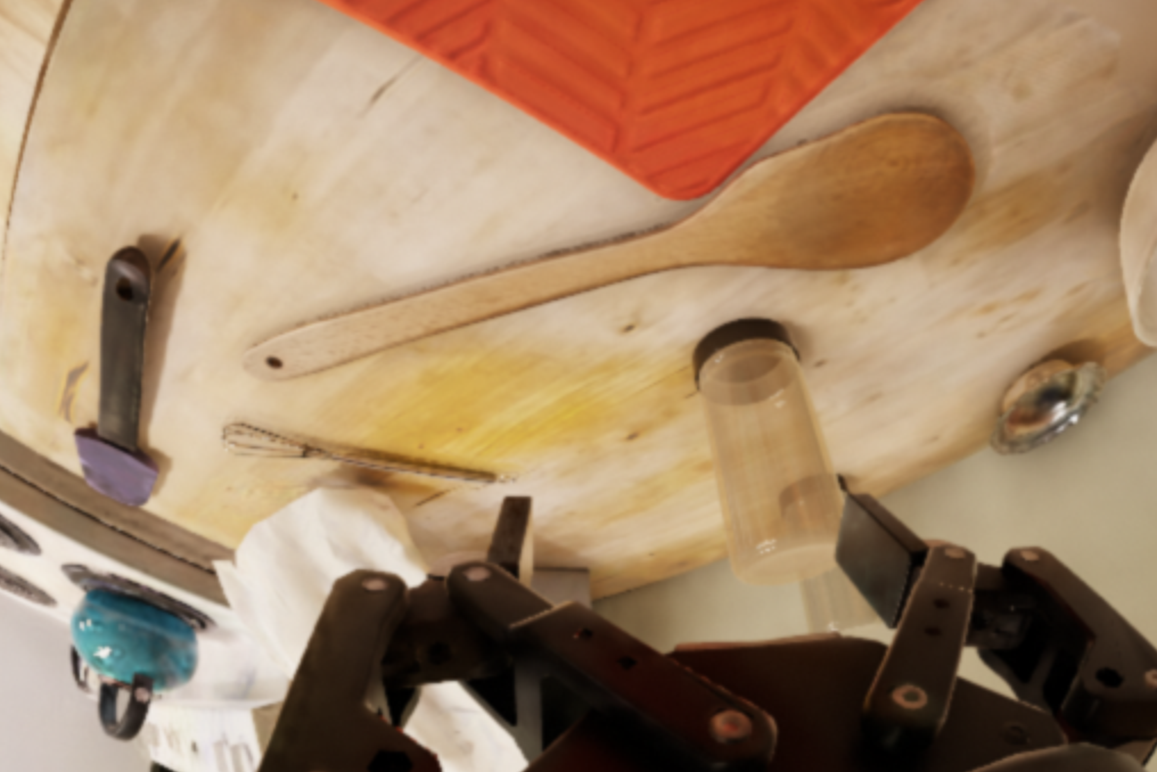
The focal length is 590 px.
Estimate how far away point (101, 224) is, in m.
0.184
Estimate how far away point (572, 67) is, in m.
0.161
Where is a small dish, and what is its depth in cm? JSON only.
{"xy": [1067, 395], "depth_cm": 30.5}
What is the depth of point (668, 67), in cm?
16.2
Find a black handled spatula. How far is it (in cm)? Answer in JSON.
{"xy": [115, 436], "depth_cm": 28.2}
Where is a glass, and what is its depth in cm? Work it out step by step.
Pixel: (745, 390)
Edge pixels: (715, 471), (828, 450)
Size in the image = √((828 − 715)² + (471 − 450)²) = 115 px
Actual size ≈ 4.5 cm
Depth = focal length × actual size / size in the image = 590 × 4.5 / 115 = 23.1 cm
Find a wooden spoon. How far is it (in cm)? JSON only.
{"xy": [923, 160], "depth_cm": 18.5}
